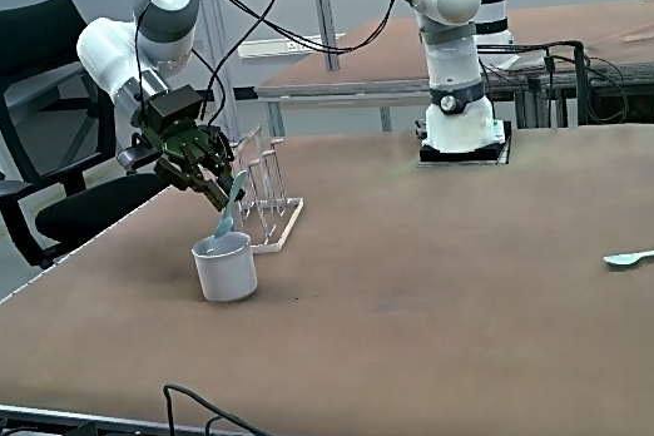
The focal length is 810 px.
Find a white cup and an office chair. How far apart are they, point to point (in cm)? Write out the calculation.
White cup: at (219, 263), depth ≈ 125.5 cm
Office chair: at (77, 127), depth ≈ 292.9 cm
Difference across the image ≈ 85.0 cm
Depth difference = 292.9 - 125.5 = 167.4 cm
Straight-line distance = √(difference across the image² + depth difference²) = √(85.0² + 167.4²) = 187.7 cm
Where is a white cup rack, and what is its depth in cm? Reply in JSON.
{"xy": [258, 137], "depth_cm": 162.4}
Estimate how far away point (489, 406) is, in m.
0.938
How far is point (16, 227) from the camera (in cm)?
247.3
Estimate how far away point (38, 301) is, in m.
1.392
